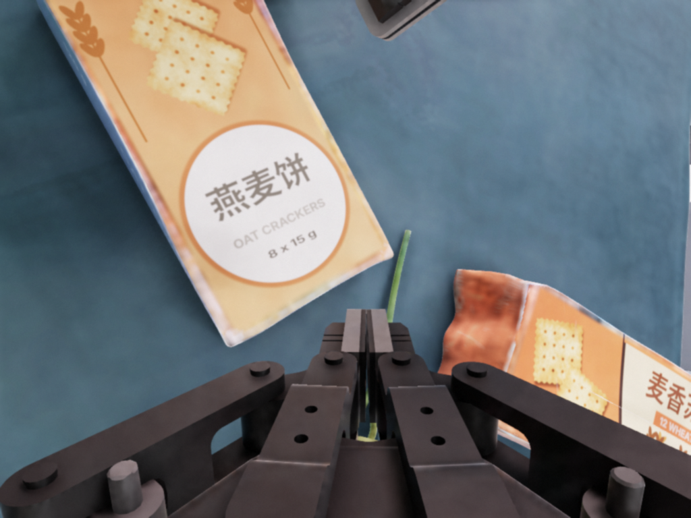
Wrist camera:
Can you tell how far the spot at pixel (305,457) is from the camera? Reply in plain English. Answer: The spot at pixel (305,457) sits about 7.3 cm away.
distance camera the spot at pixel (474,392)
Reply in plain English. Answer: 10.3 cm from the camera.
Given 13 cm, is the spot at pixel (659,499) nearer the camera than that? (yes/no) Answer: Yes.
